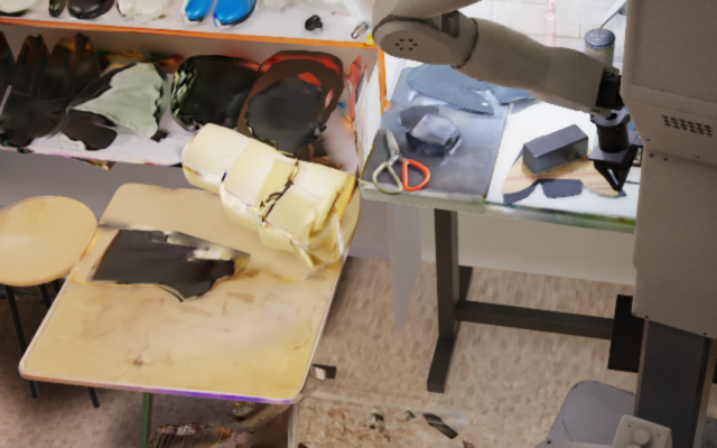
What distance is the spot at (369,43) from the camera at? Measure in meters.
2.78 m.
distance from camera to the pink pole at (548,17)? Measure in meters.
2.83 m.
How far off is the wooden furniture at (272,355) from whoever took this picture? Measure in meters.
2.63 m.
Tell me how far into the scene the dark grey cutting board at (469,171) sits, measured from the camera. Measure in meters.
2.67 m.
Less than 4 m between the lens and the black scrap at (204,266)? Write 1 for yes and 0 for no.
1
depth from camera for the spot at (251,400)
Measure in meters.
2.56 m.
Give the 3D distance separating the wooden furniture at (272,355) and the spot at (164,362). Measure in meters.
0.22 m.
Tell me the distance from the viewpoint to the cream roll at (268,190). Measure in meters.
2.75 m.
